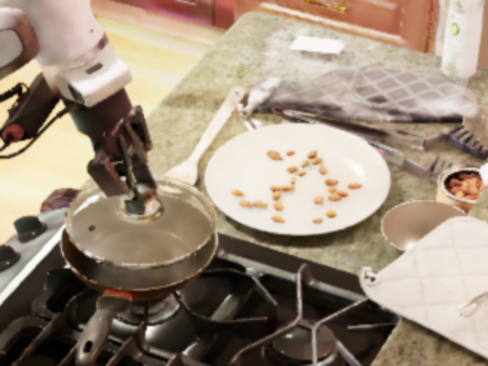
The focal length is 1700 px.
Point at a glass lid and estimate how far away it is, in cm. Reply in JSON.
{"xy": [89, 215], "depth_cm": 213.9}
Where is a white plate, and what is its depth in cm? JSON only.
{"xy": [255, 178], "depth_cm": 240.9}
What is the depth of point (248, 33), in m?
2.72
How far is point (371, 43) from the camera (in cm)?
267.8
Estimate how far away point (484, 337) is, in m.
1.87
